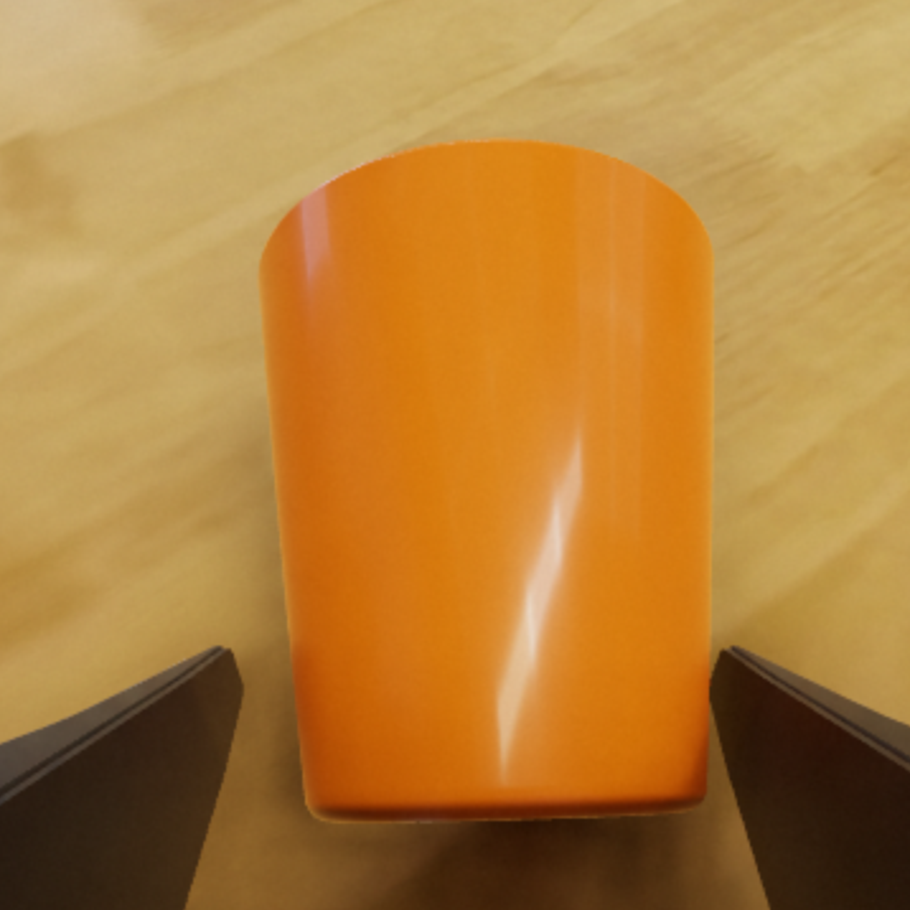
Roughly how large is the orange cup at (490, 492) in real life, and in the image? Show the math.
Real span ≈ 8.3 cm
Endpoints: (482, 140), (498, 820)
Span in the image = sqrt((498 - 482)^2 + (820 - 140)^2) = 680 px
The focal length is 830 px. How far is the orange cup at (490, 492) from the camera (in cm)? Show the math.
Distance = focal length * real span / span in the image = 830 * 8.3 / 680 = 10.1 cm
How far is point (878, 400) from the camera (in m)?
0.17
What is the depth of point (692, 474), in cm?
11.1
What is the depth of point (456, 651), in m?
0.09
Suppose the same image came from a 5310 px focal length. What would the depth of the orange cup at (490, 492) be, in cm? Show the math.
Distance = focal length * real span / span in the image = 5310 * 8.3 / 680 = 64.8 cm
